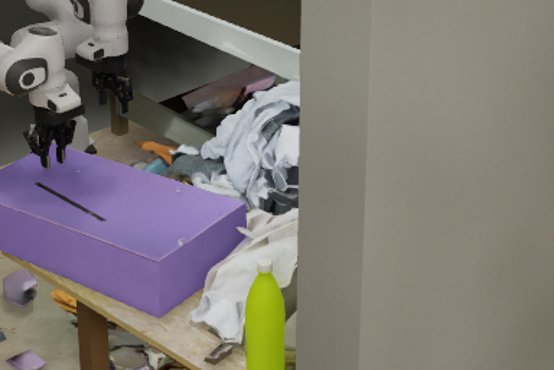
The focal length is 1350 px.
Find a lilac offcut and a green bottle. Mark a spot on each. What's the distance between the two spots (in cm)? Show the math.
Lilac offcut: pixel (18, 362), depth ≈ 416.4 cm
Green bottle: pixel (261, 338), depth ≈ 278.9 cm
Offset across the image ≈ 76.8 cm
Depth offset = 416.4 − 278.9 = 137.5 cm
Straight-line distance = √(offset across the image² + depth offset²) = √(76.8² + 137.5²) = 157.5 cm
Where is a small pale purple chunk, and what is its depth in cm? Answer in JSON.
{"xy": [26, 288], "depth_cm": 443.4}
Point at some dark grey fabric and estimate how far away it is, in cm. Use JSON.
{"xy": [194, 166], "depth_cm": 368.2}
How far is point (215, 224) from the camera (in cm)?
317.9
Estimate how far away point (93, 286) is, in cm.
319.0
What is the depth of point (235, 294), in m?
3.020
